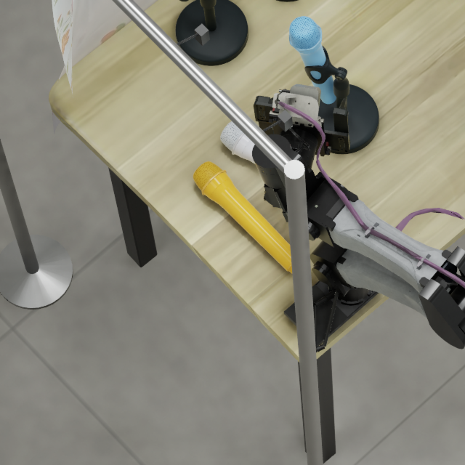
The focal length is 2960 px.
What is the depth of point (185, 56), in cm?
343.0
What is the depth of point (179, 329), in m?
5.240
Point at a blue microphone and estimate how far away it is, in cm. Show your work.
Pixel: (310, 44)
Opposite edges: (290, 44), (321, 39)
Span in the image = sqrt((321 - 290)^2 + (44 - 39)^2) = 31 px
Actual span: about 4.6 cm
Distance = focal length * actual span / span in the image = 2960 * 4.6 / 31 = 439.2 cm
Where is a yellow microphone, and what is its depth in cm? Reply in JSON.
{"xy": [229, 194], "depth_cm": 449.1}
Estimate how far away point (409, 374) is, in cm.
520.8
